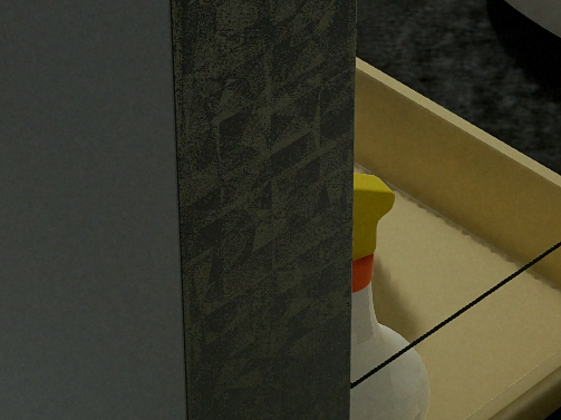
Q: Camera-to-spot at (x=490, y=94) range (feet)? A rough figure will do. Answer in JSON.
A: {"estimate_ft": 6}
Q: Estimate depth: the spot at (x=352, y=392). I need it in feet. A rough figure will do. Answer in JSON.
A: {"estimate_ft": 5}
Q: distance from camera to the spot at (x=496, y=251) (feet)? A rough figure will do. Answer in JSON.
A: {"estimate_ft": 5}
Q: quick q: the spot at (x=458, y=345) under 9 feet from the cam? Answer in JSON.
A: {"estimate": true}
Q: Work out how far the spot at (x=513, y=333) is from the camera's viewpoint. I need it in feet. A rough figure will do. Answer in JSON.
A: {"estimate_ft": 5}
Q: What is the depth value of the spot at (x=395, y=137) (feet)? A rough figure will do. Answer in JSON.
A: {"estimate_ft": 5}
